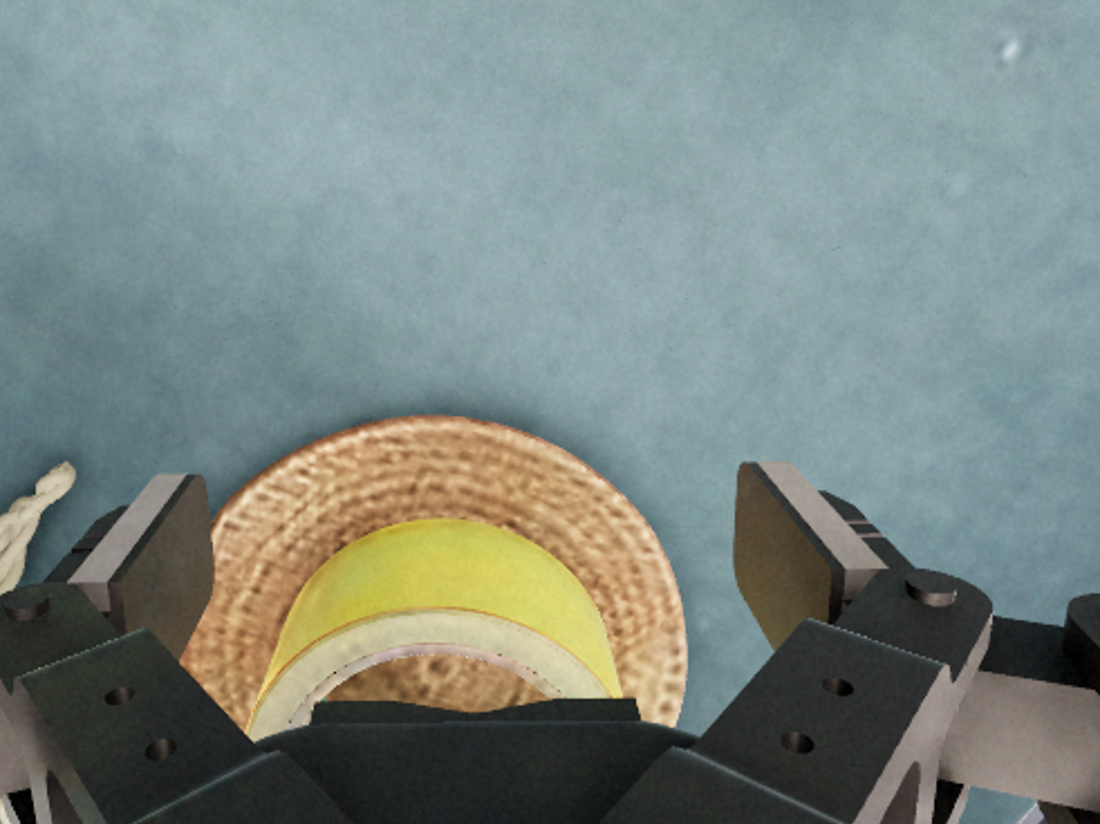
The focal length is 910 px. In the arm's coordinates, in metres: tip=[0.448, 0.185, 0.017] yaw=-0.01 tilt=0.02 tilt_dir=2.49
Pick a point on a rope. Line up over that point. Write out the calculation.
Rope: pixel (28, 509)
Where the gripper would land: (471, 351)
Gap right in the picture ~ -0.131 m
Gap up in the picture ~ -0.042 m
Picture right, in the arm's axes = (cos(yaw), sin(yaw)) = (cos(-0.01), sin(-0.01)) = (1.000, -0.010)
Picture up, in the arm's axes = (-sin(yaw), cos(yaw)) = (0.010, 1.000)
Move = gap right * picture right + gap up * picture up = -0.131 * (1.000, -0.010) + (-0.042) * (0.010, 1.000) = (-0.131, -0.041) m
Goal = tip + move = (0.448, 0.185) + (-0.131, -0.041) = (0.317, 0.144) m
Length of the move = sqrt((-0.131)**2 + (-0.041)**2) = 0.137 m
Lined up before the move (within 0.02 m)? 0.137 >= 0.02, so no
